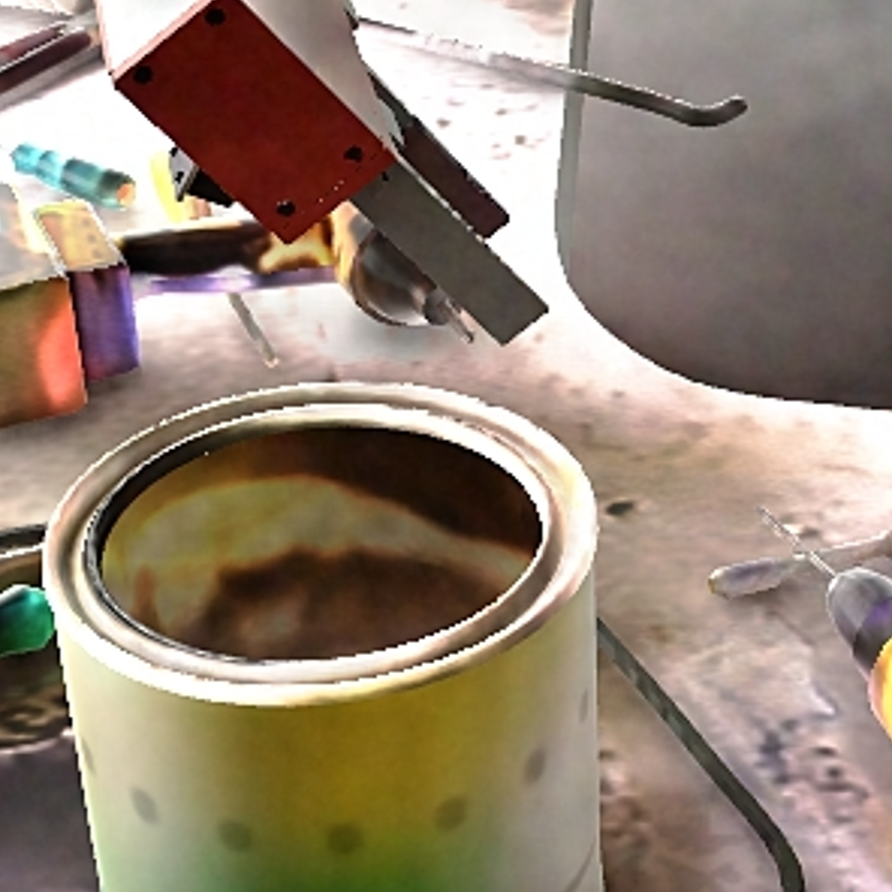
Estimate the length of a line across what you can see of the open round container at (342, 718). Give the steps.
Actual size ~ 15.2 cm
Opposite edges: (75, 739), (596, 734)
Size in the image = sqrt((596 - 75)**2 + (739 - 734)**2) = 521 px
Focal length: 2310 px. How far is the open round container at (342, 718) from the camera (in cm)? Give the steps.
Distance from the camera = focal length * actual size / size in the image = 2310 * 15.2 / 521 = 67.4 cm
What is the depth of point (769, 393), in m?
2.066
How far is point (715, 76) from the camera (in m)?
2.672
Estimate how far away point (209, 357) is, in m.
1.070
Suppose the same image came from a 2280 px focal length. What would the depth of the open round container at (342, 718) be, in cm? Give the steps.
Distance from the camera = focal length * actual size / size in the image = 2280 * 15.2 / 521 = 66.5 cm
